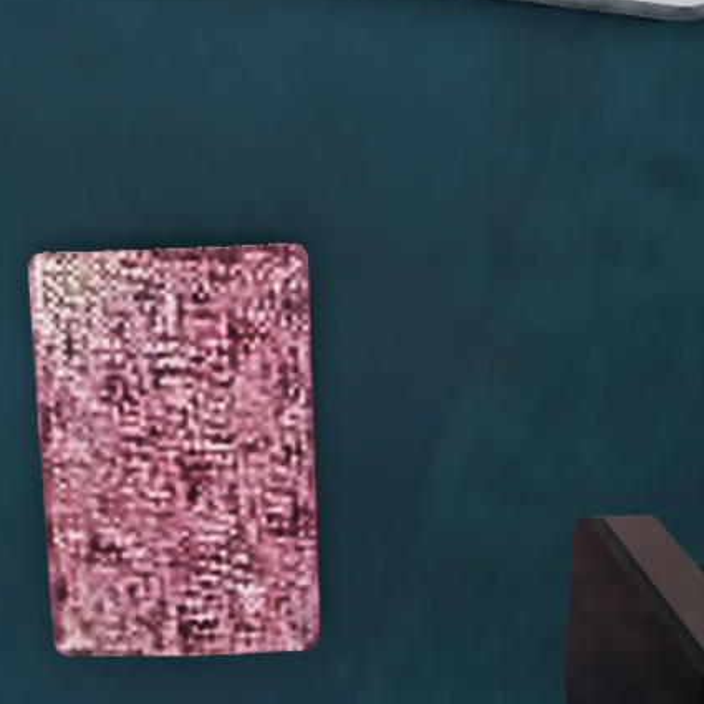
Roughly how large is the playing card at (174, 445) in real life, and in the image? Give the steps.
Real span ≈ 8.7 cm
Endpoints: (167, 250), (183, 655)
Span in pixels = sqrt((183 - 167)^2 + (655 - 250)^2) = 405 px
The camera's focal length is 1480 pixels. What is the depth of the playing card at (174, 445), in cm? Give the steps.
Distance from the camera = focal length * real span / span in pixels = 1480 * 8.7 / 405 = 31.8 cm
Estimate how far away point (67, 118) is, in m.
0.298
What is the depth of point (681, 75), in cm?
29.1
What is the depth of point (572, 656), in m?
0.146
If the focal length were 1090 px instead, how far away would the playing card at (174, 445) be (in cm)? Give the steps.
Distance from the camera = focal length * real span / span in pixels = 1090 * 8.7 / 405 = 23.4 cm
